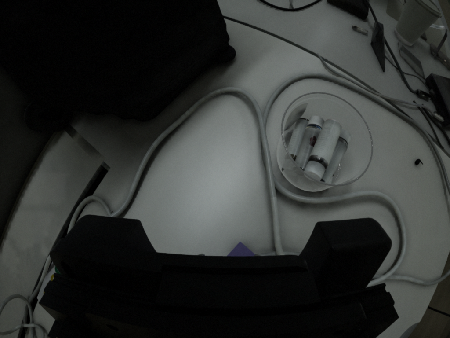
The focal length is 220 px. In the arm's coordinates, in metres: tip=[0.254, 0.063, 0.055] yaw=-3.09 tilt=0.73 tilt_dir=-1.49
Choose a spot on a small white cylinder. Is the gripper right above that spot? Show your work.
Small white cylinder: pixel (319, 163)
Where the gripper would land: (232, 247)
Offset right in the image ≈ 0.093 m
Offset up in the image ≈ 0.088 m
Image right, in the arm's axes = (cos(yaw), sin(yaw)) = (cos(-3.09), sin(-3.09)) = (-0.999, -0.052)
Image up, in the arm's axes = (-sin(yaw), cos(yaw)) = (0.052, -0.999)
Move = offset right · image right + offset up · image up = 0.093 · (-0.999, -0.052) + 0.088 · (0.052, -0.999) = (-0.088, -0.093) m
New position = tip + move = (0.254, 0.063) + (-0.088, -0.093) = (0.166, -0.030) m
Length of the move = √((-0.088)² + (-0.093)²) = 0.128 m
Lined up (within 0.02 m)? 0.128 ≥ 0.02, so no
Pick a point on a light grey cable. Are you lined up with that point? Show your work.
Light grey cable: pixel (320, 75)
Where the gripper would land: (232, 247)
Offset right in the image ≈ 0.148 m
Offset up in the image ≈ 0.264 m
Image right, in the arm's axes = (cos(yaw), sin(yaw)) = (cos(-3.09), sin(-3.09)) = (-0.999, -0.052)
Image up, in the arm's axes = (-sin(yaw), cos(yaw)) = (0.052, -0.999)
Move = offset right · image right + offset up · image up = 0.148 · (-0.999, -0.052) + 0.264 · (0.052, -0.999) = (-0.134, -0.271) m
New position = tip + move = (0.254, 0.063) + (-0.134, -0.271) = (0.120, -0.208) m
Length of the move = √((-0.134)² + (-0.271)²) = 0.302 m
Lined up (within 0.02 m)? 0.302 ≥ 0.02, so no
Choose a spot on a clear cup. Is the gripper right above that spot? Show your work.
Clear cup: pixel (325, 104)
Where the gripper would land: (232, 247)
Offset right in the image ≈ 0.119 m
Offset up in the image ≈ 0.170 m
Image right, in the arm's axes = (cos(yaw), sin(yaw)) = (cos(-3.09), sin(-3.09)) = (-0.999, -0.052)
Image up, in the arm's axes = (-sin(yaw), cos(yaw)) = (0.052, -0.999)
Move = offset right · image right + offset up · image up = 0.119 · (-0.999, -0.052) + 0.170 · (0.052, -0.999) = (-0.110, -0.176) m
New position = tip + move = (0.254, 0.063) + (-0.110, -0.176) = (0.144, -0.113) m
Length of the move = √((-0.110)² + (-0.176)²) = 0.208 m
Lined up (within 0.02 m)? 0.208 ≥ 0.02, so no
